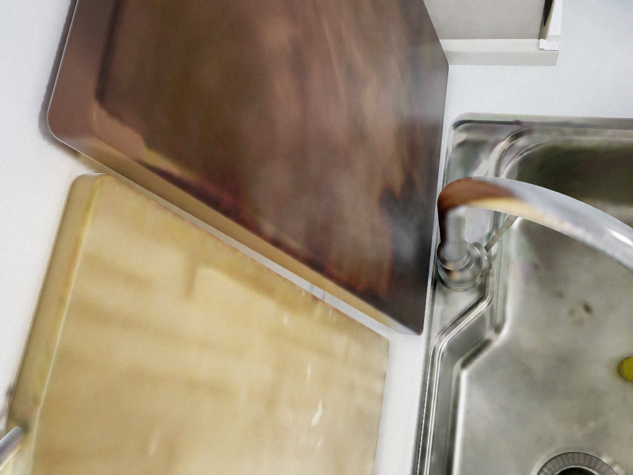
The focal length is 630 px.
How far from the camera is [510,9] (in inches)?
26.06

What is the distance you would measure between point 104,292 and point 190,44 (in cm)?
11.8

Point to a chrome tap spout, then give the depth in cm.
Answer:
[514,196], 40.5 cm

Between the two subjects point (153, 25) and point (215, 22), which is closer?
point (153, 25)

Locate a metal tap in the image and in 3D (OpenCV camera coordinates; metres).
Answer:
(472, 274), at (0.161, 0.039, 0.647)

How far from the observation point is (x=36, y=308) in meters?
0.258

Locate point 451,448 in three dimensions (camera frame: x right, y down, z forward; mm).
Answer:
(173, 271, 802)

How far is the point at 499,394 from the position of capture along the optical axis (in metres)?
0.815

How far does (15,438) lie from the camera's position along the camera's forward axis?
9.33 inches

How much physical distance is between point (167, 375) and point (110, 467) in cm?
5.1

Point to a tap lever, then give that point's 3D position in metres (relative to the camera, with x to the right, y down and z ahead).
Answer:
(501, 232), at (0.191, -0.005, 0.648)

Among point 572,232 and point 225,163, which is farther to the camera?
point 572,232

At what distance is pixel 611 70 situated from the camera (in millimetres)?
708

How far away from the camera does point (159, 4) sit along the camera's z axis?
0.265 m

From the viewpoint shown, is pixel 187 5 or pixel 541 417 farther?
pixel 541 417

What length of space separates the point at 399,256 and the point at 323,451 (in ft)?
0.610

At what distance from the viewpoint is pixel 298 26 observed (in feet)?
1.255

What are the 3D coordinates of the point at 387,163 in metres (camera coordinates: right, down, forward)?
(0.062, -0.064, 0.544)

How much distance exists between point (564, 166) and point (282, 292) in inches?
19.66

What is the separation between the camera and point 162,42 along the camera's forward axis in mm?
267
